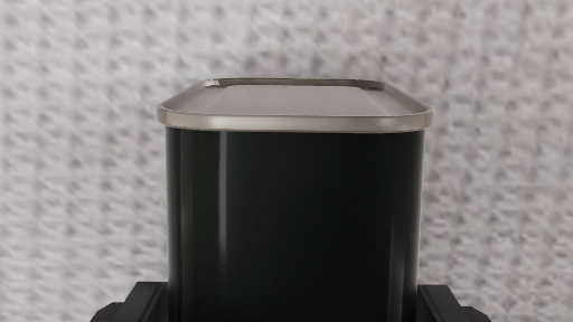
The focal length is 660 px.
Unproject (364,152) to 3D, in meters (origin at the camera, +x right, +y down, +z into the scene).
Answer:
(0.014, -0.002, 0.121)

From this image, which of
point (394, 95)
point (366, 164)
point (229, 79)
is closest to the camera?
point (366, 164)

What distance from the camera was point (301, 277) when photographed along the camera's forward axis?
126mm

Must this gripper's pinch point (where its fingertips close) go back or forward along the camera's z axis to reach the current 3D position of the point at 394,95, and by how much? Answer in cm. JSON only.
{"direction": "forward", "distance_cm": 2.4}

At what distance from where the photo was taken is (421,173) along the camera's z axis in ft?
0.42

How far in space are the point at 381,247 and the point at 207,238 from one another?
0.03 meters

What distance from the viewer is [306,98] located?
161mm

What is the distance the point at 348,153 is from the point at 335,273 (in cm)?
2.3

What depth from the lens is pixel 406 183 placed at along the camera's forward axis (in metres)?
0.12

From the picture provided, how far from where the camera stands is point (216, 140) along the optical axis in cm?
12.1

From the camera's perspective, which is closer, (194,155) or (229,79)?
(194,155)

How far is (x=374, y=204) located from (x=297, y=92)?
2.46 inches

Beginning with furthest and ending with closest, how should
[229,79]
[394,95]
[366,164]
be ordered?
[229,79] > [394,95] > [366,164]

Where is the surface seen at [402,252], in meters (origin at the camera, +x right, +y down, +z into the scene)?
(0.023, 0.018, 0.128)

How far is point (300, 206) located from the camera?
0.404 ft

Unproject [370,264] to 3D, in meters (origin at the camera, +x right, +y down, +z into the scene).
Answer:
(0.016, 0.020, 0.125)

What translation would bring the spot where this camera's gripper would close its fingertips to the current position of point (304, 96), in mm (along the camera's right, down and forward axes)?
(4, -54, 17)

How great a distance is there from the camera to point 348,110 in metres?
0.14

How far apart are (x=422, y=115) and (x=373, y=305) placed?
38 mm

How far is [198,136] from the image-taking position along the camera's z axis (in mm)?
122

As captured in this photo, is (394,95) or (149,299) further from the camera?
(394,95)

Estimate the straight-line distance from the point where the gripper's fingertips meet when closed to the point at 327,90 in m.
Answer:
0.07

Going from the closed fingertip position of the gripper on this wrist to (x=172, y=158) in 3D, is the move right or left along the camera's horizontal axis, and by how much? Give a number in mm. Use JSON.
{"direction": "left", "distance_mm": 23}

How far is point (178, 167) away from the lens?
0.413 ft

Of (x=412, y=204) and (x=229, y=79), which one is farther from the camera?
(x=229, y=79)
